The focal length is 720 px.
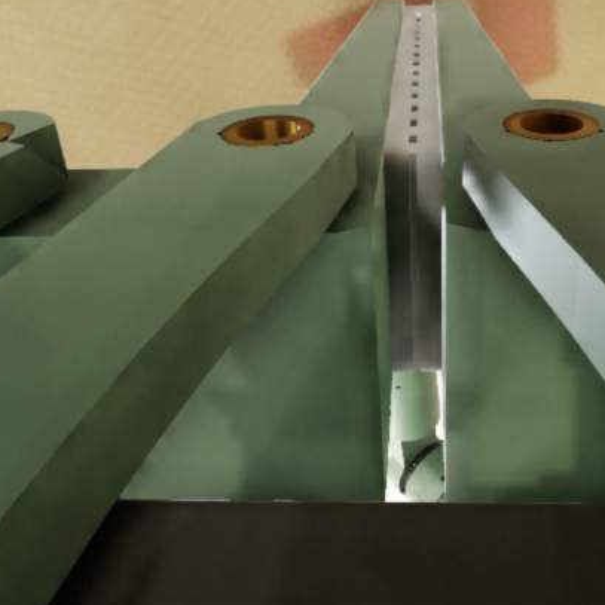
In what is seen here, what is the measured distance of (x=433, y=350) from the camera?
0.065 m

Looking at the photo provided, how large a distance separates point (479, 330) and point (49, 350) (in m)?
0.027

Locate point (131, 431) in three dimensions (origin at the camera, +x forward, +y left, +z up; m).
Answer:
(0.026, 0.006, -0.004)

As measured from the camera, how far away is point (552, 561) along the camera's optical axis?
2.3cm

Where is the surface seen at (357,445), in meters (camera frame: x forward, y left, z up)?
(0.052, -0.004, -0.010)

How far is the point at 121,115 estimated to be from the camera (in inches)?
4.76

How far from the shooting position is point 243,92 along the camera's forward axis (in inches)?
4.83

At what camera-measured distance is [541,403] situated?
0.156 ft

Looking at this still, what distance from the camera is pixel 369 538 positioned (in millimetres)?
24

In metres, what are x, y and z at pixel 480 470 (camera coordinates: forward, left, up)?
(0.052, -0.013, -0.012)

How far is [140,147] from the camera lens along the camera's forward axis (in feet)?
0.412

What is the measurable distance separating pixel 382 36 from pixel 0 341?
0.237 ft

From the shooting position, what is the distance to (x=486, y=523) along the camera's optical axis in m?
0.024

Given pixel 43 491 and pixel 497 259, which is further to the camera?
pixel 497 259

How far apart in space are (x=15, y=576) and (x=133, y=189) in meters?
0.022

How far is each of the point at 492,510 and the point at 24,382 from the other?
0.053 feet

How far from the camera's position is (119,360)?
1.02 inches
